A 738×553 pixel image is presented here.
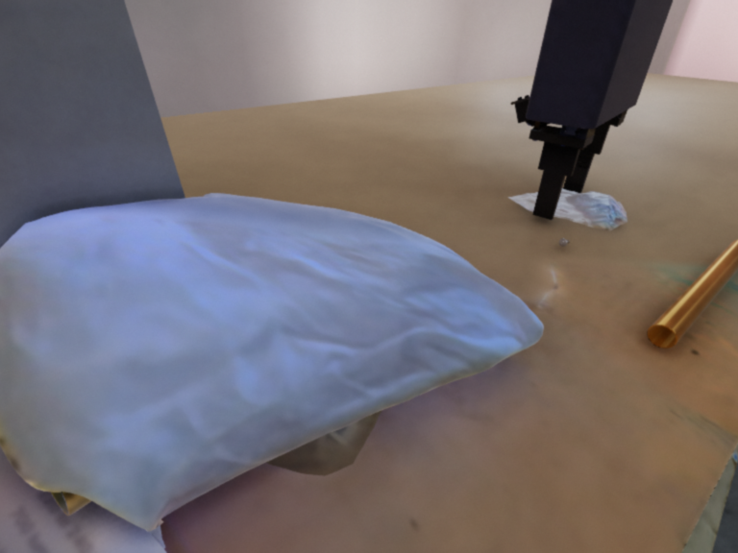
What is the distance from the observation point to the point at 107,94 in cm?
19.6

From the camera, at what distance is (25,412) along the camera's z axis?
86 millimetres

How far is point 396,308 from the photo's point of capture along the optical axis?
15.1 centimetres

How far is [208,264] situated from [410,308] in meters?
0.075

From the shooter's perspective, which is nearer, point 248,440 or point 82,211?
point 248,440

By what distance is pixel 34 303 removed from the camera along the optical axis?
0.354ft

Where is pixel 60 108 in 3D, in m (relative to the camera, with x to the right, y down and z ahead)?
(-0.137, -0.075, 0.185)

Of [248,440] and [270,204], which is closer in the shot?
[248,440]

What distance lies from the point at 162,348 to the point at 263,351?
25 mm

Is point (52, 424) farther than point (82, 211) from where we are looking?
No

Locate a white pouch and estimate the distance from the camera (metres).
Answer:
[127, 362], 0.099 metres

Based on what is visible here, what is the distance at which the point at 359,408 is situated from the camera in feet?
0.417

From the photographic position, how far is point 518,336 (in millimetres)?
168

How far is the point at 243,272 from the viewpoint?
0.479ft

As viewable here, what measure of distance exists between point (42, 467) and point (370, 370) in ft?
0.265

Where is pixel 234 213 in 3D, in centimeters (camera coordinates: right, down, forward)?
(-6.9, -3.2, 21.4)

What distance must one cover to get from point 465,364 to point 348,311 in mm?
49

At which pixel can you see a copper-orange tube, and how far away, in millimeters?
(690, 302), 219 millimeters

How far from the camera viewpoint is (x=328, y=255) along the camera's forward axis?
176 millimetres
